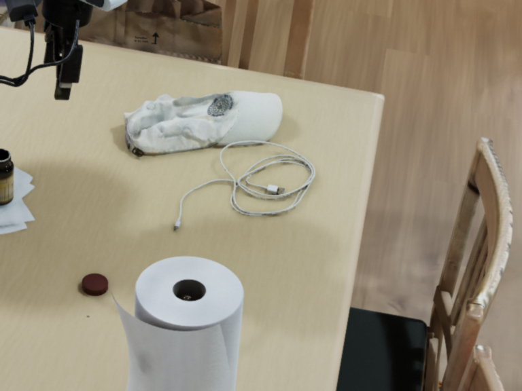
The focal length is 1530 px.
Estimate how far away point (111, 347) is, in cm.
224.6
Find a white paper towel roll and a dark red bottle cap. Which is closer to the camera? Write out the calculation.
White paper towel roll: pixel (200, 310), depth ≈ 190.5 cm
Dark red bottle cap: pixel (94, 286), depth ≈ 232.8 cm
Compare the depths: 190.5 < 232.8
Closer to the camera: white paper towel roll
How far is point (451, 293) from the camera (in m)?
2.754
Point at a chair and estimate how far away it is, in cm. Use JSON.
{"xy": [387, 340], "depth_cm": 274.9}
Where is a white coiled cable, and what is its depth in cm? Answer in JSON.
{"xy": [273, 191], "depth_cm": 256.4}
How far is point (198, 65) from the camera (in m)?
2.846
